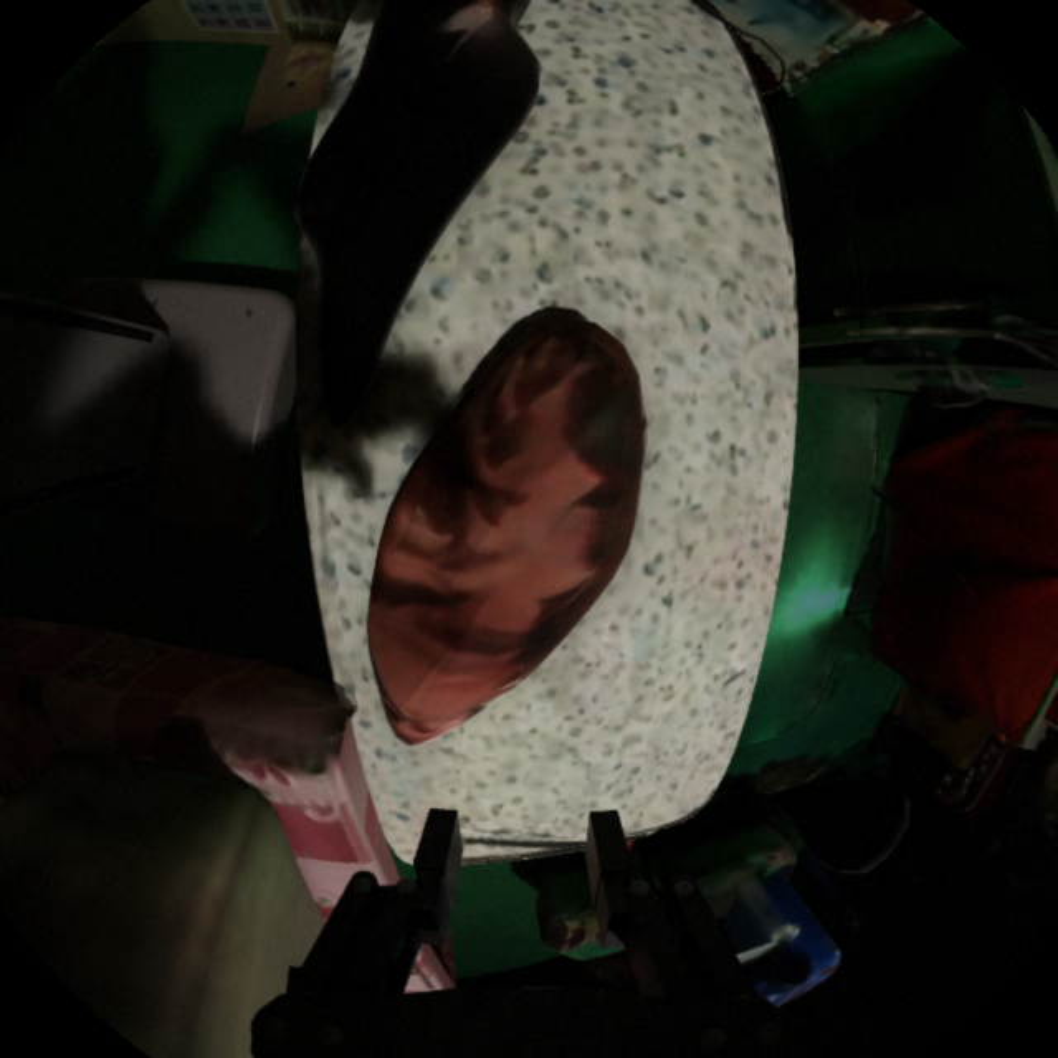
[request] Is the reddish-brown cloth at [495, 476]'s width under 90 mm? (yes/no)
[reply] No
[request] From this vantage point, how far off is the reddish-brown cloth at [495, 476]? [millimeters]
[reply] Relative to the camera, the reddish-brown cloth at [495, 476] sits at a depth of 204 mm.
